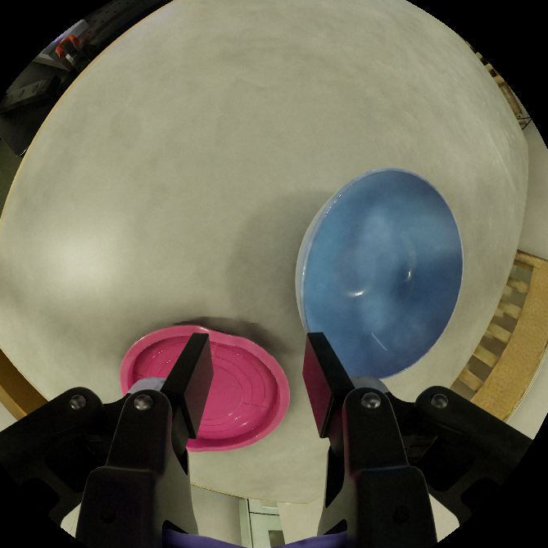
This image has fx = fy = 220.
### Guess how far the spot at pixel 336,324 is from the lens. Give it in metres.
0.183 m

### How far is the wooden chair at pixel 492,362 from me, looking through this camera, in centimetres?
26.1 cm

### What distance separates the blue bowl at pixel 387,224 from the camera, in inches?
7.0 in

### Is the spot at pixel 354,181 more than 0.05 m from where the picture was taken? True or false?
true

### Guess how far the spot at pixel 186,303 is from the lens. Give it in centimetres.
17.8 cm

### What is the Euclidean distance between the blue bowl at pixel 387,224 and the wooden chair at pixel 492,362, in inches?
16.7 in

